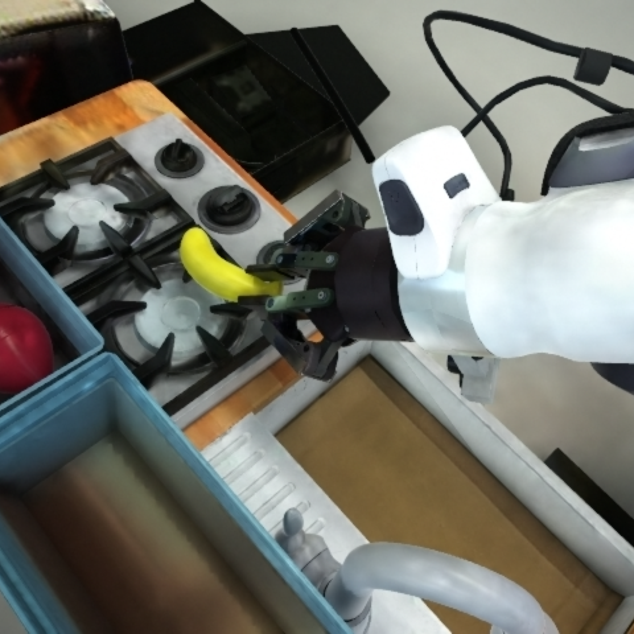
Q1. 7 cm: is the stove knob at (x=223, y=200) wider than that? Return JSON.
A1. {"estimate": false}

Q2. Not the pixel distance, the real one: how far is the yellow banana at (x=209, y=271) from the grey tap faucet at (x=513, y=606) (cm)? Return JSON.
A2. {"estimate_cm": 33.0}

Q3. Please tell me the depth of the grey tap faucet at (x=513, y=606) as seen from the camera. Give it in cm. Return JSON.
A3. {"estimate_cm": 26.1}

Q4. Which is the far one, the stove knob at (x=223, y=200) or the yellow banana? Return JSON.
A4. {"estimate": "stove knob"}

